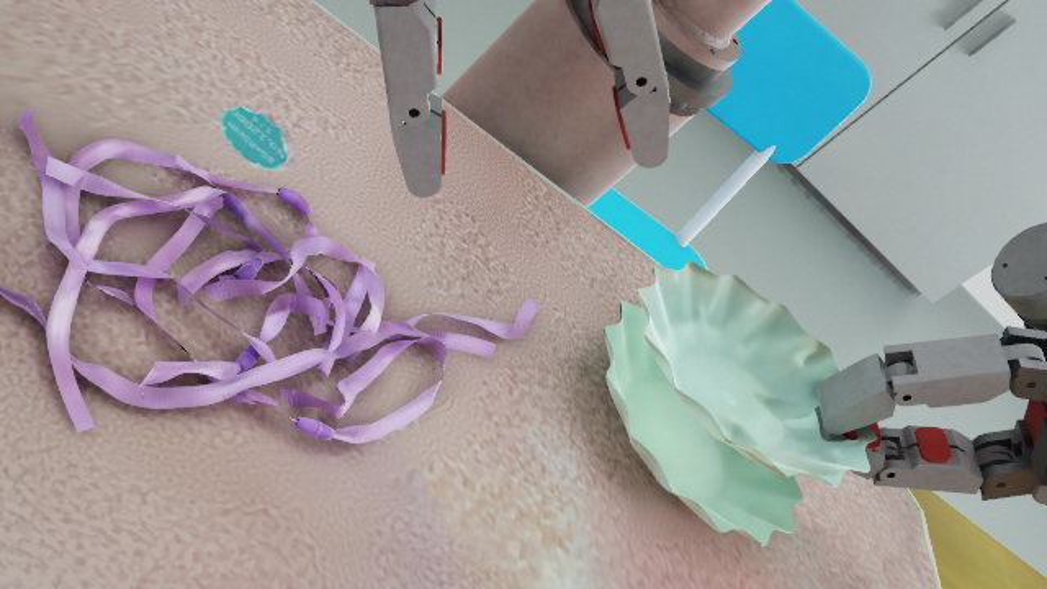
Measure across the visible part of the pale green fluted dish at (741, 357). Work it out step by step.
Real span: about 18.1 cm
Edges: (654, 283), (856, 471)
Span in pixels = sqrt((856 - 654)^2 + (471 - 283)^2) = 276 px
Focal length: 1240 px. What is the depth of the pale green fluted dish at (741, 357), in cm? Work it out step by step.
Distance = focal length * real span / span in pixels = 1240 * 18.1 / 276 = 81.3 cm
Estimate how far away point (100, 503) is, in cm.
52.9
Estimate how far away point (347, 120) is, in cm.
82.5
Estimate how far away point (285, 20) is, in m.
0.84
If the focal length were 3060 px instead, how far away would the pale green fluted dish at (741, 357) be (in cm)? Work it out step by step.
Distance = focal length * real span / span in pixels = 3060 * 18.1 / 276 = 200.7 cm
